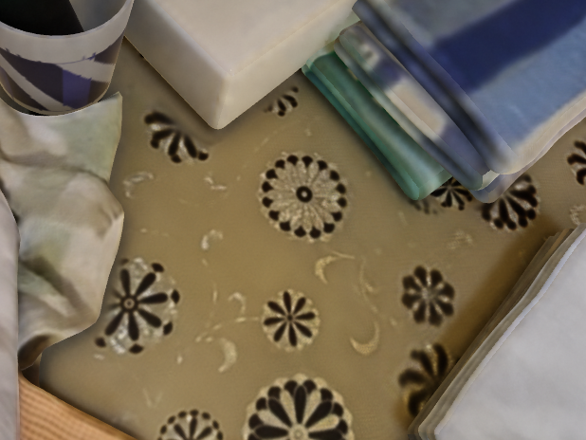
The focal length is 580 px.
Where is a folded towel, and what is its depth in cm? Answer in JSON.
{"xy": [448, 134], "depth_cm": 40.8}
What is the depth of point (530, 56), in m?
0.416
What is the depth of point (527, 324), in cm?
36.9
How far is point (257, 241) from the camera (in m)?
0.405
